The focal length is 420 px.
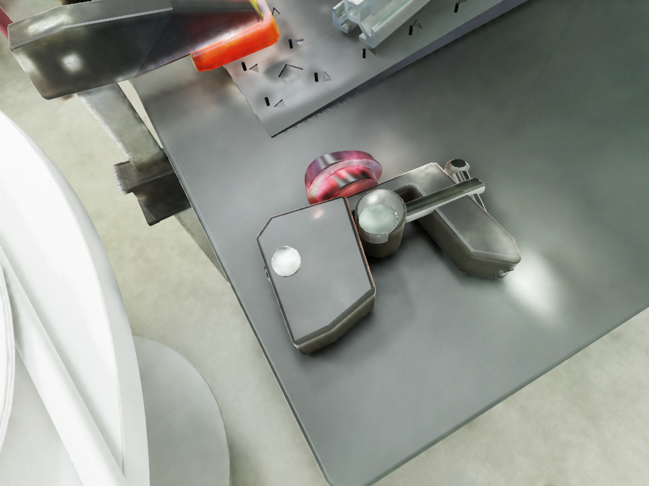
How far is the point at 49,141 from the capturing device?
4.070 ft

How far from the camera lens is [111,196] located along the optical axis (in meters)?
1.143

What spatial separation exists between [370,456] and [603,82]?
0.183m

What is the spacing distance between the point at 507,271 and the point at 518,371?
33 mm

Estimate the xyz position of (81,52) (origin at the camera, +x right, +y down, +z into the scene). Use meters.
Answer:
(-0.097, -0.077, 0.166)

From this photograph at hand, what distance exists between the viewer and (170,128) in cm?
19.3

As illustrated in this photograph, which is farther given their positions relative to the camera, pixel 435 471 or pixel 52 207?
pixel 435 471

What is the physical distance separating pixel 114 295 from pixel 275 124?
162 mm

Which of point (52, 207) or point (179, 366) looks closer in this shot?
point (52, 207)

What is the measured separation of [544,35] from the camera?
19.6 cm

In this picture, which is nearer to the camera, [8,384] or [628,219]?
[628,219]

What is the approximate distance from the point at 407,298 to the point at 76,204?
0.831 feet

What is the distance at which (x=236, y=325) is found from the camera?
968 millimetres

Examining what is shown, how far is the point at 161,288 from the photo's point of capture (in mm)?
1021

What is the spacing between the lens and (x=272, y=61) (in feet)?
0.656

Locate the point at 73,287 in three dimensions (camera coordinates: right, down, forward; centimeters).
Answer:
(-15.3, 2.7, 25.3)

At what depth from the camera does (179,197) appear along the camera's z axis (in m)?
0.254
